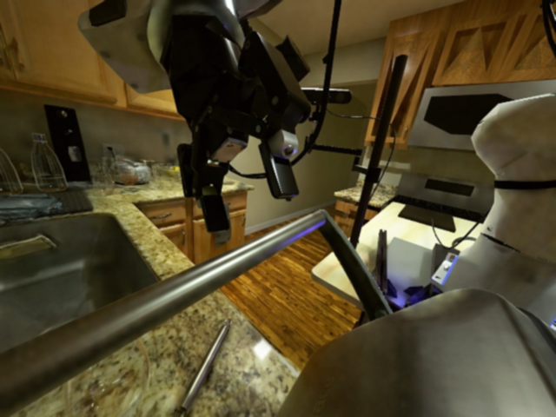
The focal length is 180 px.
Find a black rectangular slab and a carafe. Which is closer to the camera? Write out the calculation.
Black rectangular slab: pixel (66, 119), depth ≈ 101.1 cm
Carafe: pixel (45, 168), depth ≈ 91.3 cm
Comparison: 91.3 < 101.1
Closer: carafe
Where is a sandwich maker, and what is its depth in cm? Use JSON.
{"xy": [420, 361], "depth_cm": 10.0}
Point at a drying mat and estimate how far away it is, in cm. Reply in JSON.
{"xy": [72, 205], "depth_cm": 82.9}
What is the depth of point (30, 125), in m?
1.038
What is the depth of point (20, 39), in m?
0.792
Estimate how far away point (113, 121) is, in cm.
128.1
